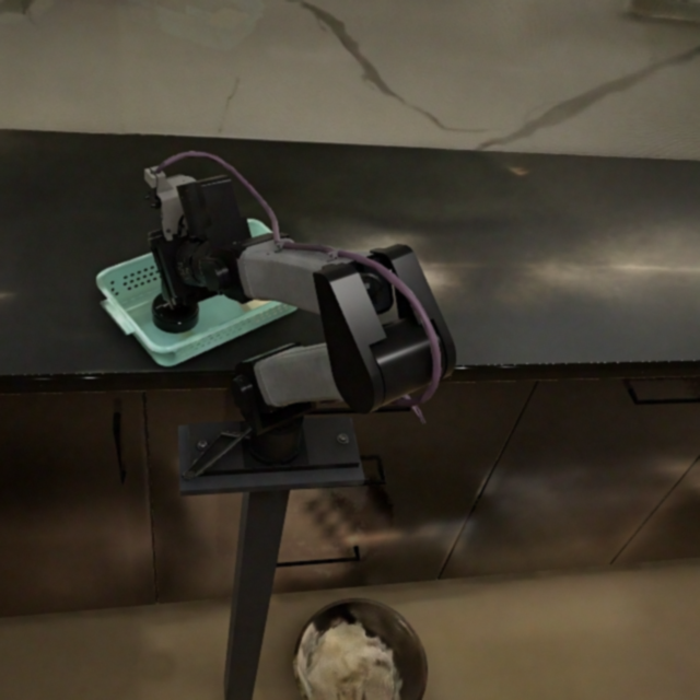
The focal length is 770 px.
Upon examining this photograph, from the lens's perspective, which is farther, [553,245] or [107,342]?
[553,245]

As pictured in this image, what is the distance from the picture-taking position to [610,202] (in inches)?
58.74

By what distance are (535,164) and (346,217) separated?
1.509 feet

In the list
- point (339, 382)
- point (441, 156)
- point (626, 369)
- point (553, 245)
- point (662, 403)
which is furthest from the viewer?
point (441, 156)

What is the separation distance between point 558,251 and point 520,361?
304mm

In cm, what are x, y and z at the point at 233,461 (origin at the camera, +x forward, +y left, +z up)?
(93.4, 14.2, -13.5)

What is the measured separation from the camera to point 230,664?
1385 mm

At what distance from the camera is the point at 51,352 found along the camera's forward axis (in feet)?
3.37

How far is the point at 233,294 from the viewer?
0.82m

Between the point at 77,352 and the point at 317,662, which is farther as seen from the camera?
the point at 317,662

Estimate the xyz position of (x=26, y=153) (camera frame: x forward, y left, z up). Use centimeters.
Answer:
(131.5, 55.4, 33.6)

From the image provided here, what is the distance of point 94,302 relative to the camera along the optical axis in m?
1.10

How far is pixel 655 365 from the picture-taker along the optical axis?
1197 millimetres

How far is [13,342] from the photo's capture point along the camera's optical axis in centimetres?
102.8

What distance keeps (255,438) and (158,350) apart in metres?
0.18

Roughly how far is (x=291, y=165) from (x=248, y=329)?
0.44 m

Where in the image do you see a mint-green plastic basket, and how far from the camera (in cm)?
[137, 307], 110.2 cm

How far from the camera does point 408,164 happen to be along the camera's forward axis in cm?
147.5
